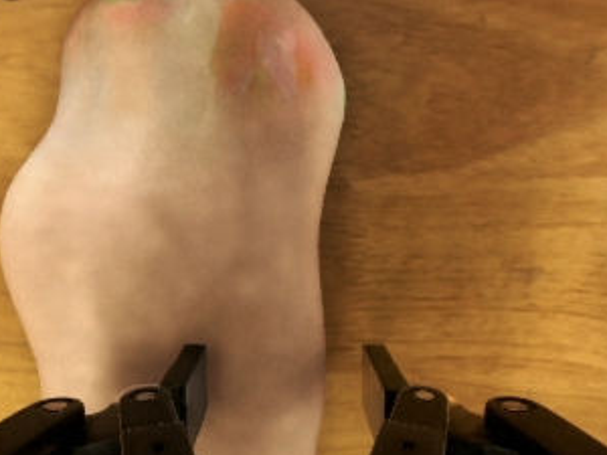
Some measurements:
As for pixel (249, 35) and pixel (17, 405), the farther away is pixel (17, 405).
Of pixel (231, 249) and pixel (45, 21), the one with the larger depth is pixel (45, 21).
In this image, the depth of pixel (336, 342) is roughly 7.4 inches.
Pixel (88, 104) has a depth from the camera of 5.9 inches.
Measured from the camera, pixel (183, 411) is 4.8 inches away.
